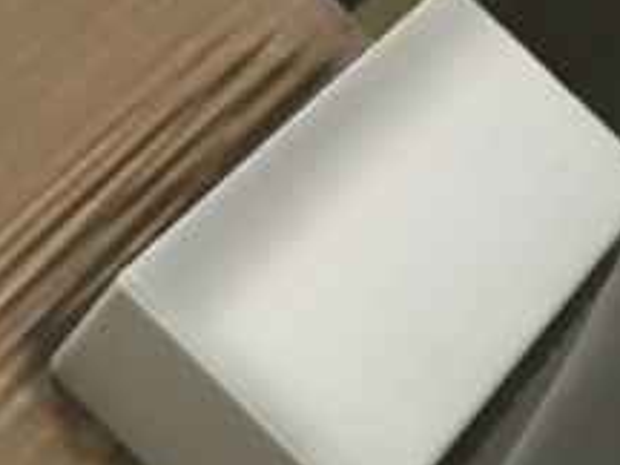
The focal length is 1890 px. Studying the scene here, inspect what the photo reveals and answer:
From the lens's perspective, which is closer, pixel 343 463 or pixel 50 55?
pixel 343 463

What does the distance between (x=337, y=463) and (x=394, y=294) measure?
4.7 cm

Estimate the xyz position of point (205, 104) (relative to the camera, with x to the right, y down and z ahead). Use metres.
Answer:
(-0.026, -0.032, 0.476)

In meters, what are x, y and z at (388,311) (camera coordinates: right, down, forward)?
(0.017, 0.017, 0.412)

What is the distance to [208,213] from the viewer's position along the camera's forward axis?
402mm

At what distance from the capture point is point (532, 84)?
471 millimetres

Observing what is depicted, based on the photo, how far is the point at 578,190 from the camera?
0.459m

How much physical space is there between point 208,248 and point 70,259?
0.050 m

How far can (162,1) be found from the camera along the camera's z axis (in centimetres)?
48.4

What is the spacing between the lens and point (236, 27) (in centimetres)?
49.4

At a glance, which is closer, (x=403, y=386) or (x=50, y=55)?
(x=403, y=386)

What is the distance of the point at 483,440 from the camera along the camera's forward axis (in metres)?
0.430

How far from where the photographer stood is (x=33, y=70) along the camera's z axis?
452mm

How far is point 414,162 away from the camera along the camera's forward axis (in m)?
0.438

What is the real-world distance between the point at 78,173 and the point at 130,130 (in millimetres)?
21

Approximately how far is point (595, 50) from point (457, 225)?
0.399 feet

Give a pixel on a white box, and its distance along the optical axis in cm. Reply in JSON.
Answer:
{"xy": [437, 256], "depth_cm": 42.7}
